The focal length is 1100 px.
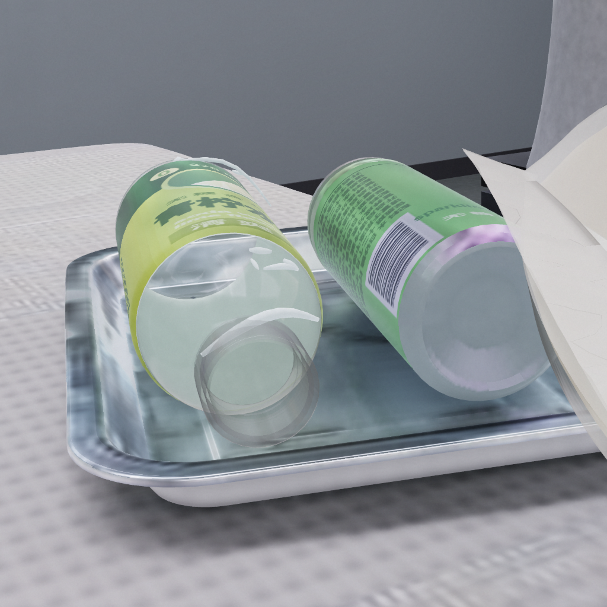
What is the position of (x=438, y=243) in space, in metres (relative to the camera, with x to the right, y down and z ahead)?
(0.039, -0.018, 0.320)

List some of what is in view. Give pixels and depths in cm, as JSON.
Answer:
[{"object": "green drink can", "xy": [433, 297], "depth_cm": 32.1}]

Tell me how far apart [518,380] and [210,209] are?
10.9 cm

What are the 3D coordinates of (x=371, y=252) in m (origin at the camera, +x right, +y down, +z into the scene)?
(0.022, -0.017, 0.361)

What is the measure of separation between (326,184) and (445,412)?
0.142 meters

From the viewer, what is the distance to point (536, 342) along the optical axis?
0.332m

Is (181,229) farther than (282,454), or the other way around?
(181,229)

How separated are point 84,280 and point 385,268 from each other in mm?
147

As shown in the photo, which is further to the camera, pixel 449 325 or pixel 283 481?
pixel 449 325

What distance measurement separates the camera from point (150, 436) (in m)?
0.326

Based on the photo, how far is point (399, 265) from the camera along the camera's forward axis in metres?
0.333

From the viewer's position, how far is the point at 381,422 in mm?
327

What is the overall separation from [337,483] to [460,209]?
4.06 inches

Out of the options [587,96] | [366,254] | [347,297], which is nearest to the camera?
[366,254]

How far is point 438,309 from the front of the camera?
12.77 inches

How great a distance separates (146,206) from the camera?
1.285 feet

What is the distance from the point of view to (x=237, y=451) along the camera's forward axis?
1.020 ft

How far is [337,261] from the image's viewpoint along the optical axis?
402mm
